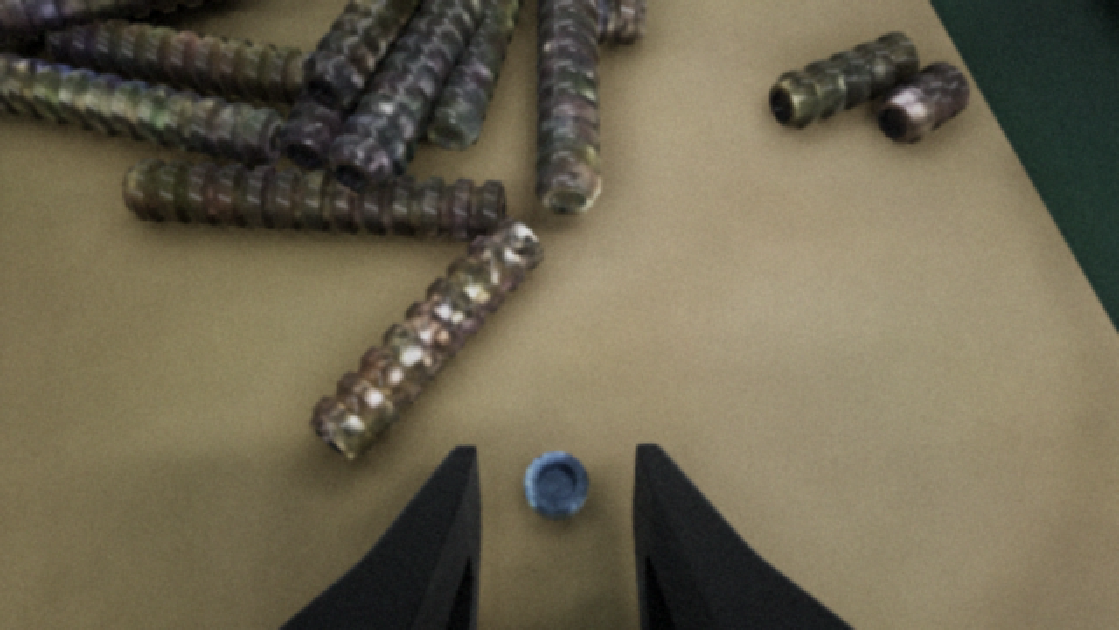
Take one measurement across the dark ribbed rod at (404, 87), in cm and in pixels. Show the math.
Physical span ≈ 1.2 cm
Opposite edges: (379, 73), (433, 105)
Apparent span = sqrt((433 - 379)^2 + (105 - 73)^2) = 63 px
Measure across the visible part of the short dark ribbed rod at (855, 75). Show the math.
Physical span ≈ 3.1 cm
Opposite edges: (771, 109), (917, 52)
Apparent span = sqrt((917 - 771)^2 + (109 - 52)^2) = 157 px
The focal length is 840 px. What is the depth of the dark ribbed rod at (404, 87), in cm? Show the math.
Distance from the camera = focal length * physical span / apparent span = 840 * 1.2 / 63 = 16.0 cm
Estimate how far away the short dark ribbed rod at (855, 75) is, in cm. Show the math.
Distance from the camera = focal length * physical span / apparent span = 840 * 3.1 / 157 = 16.6 cm
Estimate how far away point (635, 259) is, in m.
0.156
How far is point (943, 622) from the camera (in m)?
0.127
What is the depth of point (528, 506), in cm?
13.4
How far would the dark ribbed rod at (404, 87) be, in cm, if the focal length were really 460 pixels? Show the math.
Distance from the camera = focal length * physical span / apparent span = 460 * 1.2 / 63 = 8.8 cm
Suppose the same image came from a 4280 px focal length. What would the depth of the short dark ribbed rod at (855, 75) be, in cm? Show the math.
Distance from the camera = focal length * physical span / apparent span = 4280 * 3.1 / 157 = 84.5 cm
